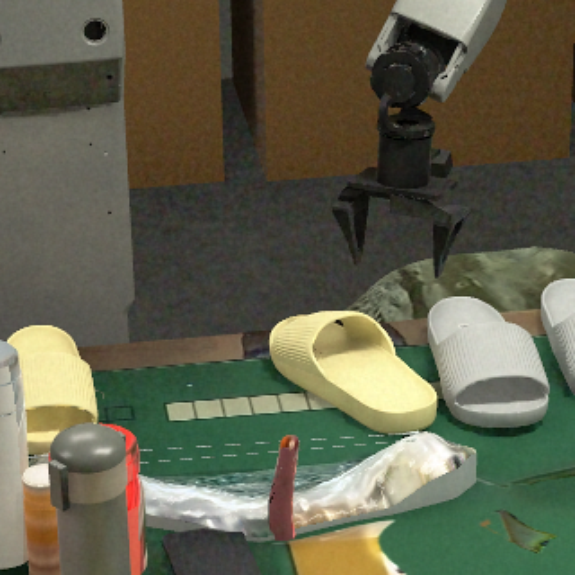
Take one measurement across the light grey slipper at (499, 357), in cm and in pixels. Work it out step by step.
True span: about 10.7 cm
Opposite edges: (438, 375), (535, 348)
Span in the image = sqrt((535 - 438)^2 + (375 - 348)^2) = 101 px
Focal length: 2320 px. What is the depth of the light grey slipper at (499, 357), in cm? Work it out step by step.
Depth = focal length * true span / span in the image = 2320 * 10.7 / 101 = 245.8 cm
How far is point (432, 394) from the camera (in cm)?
247.2
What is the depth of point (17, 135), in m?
2.672
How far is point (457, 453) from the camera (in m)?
2.336
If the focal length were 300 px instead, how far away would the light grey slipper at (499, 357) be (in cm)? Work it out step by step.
Depth = focal length * true span / span in the image = 300 * 10.7 / 101 = 31.8 cm
